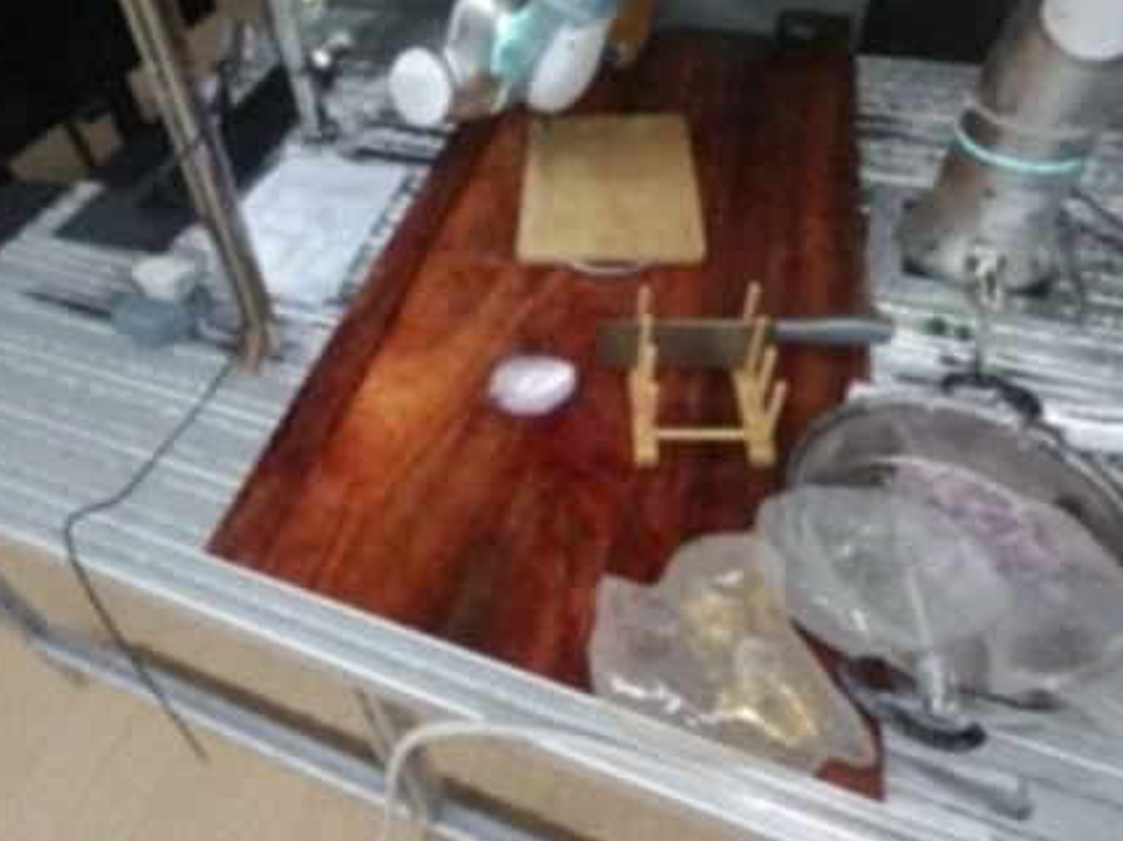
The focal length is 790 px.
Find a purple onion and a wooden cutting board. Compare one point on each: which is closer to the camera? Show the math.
Purple onion: pixel (515, 386), depth ≈ 82.4 cm
Wooden cutting board: pixel (586, 196), depth ≈ 108.4 cm
Comparison: 82.4 < 108.4
Closer: purple onion
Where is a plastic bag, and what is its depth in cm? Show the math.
Pixel: (747, 689)
Edge pixels: (630, 733), (798, 634)
Span in the image = √((798 - 630)² + (733 - 634)²) = 195 px
Actual span ≈ 15.1 cm
Depth = focal length · actual span / span in the image = 790 · 15.1 / 195 = 61.2 cm
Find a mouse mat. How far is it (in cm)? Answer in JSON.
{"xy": [117, 222], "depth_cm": 116.4}
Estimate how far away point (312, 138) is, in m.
1.21
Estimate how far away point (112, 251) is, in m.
1.12
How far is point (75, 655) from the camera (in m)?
1.28
